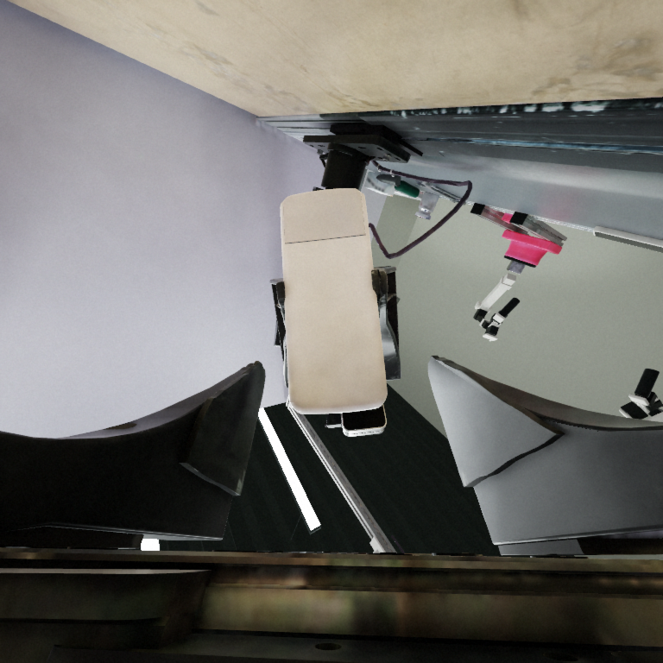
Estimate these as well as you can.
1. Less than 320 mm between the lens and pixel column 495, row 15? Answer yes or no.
Yes
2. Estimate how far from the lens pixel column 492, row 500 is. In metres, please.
0.099 m
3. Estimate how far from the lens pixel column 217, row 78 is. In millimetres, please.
372 mm
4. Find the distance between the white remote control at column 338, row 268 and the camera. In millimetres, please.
154 mm
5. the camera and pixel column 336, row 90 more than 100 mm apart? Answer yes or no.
Yes
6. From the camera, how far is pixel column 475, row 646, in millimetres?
25 mm
